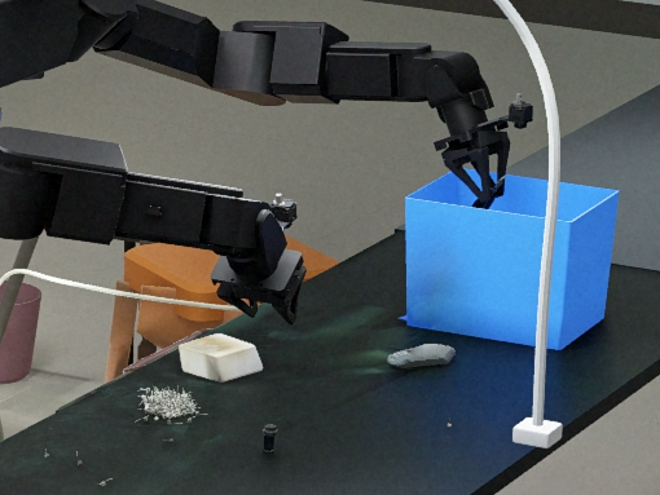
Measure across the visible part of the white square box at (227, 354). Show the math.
Real size ~ 10.0 cm
Edge pixels: (182, 368), (254, 347)
Size in the image = sqrt((254 - 182)**2 + (368 - 347)**2) = 75 px
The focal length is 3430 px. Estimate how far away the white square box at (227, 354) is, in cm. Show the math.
Distance = focal length * real size / size in the image = 3430 * 10.0 / 75 = 457.3 cm
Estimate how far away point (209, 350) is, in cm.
453.0
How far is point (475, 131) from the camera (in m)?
4.734
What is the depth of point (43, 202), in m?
4.020
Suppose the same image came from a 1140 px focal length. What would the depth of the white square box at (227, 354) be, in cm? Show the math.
Distance = focal length * real size / size in the image = 1140 * 10.0 / 75 = 152.0 cm
